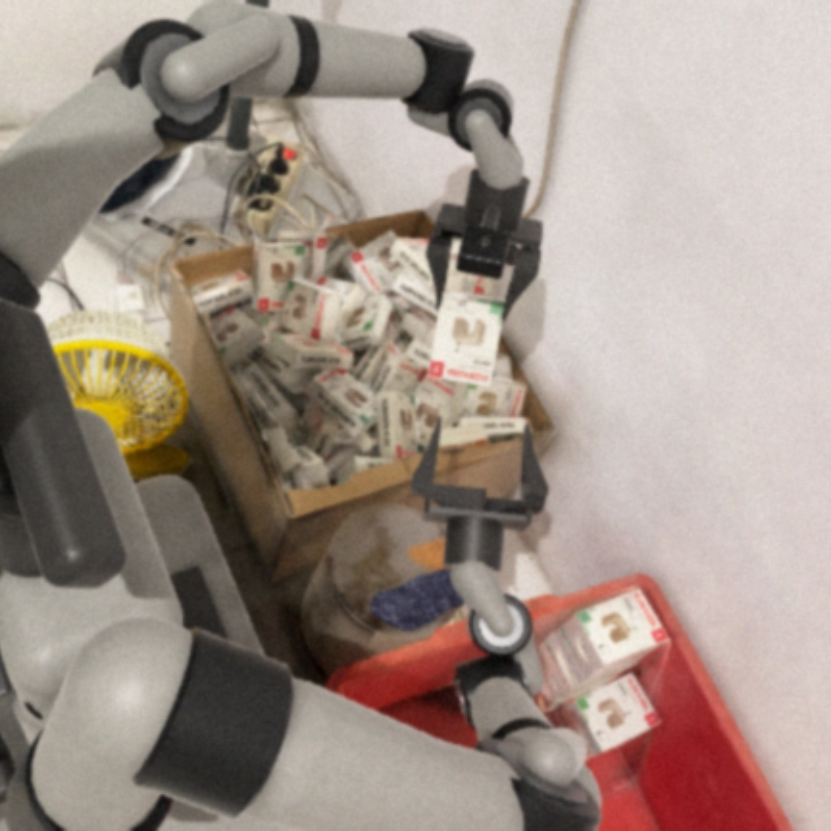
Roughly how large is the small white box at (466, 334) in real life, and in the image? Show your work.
Real span ~ 9.0 cm
Opposite edges: (459, 380), (474, 294)
Span in the image = sqrt((474 - 459)**2 + (380 - 294)**2) = 87 px
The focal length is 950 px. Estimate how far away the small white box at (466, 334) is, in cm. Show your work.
Depth = focal length * real span / span in the image = 950 * 9.0 / 87 = 98.3 cm
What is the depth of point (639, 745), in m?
1.199
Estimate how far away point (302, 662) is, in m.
1.249
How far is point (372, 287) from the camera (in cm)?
135.2
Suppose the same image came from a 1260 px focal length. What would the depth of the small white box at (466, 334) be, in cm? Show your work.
Depth = focal length * real span / span in the image = 1260 * 9.0 / 87 = 130.3 cm
